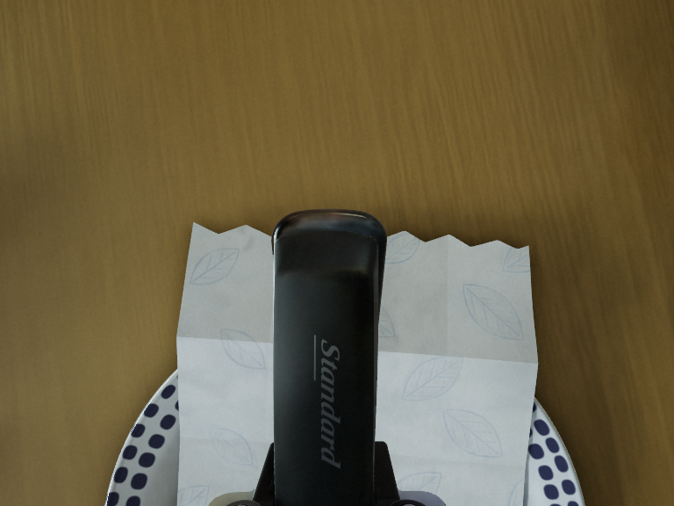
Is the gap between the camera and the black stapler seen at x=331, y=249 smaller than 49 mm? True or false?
False

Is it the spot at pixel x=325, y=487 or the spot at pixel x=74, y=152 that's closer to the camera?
The spot at pixel x=325, y=487

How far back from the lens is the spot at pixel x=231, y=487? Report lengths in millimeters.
231 mm

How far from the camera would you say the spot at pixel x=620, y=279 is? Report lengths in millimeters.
239 mm

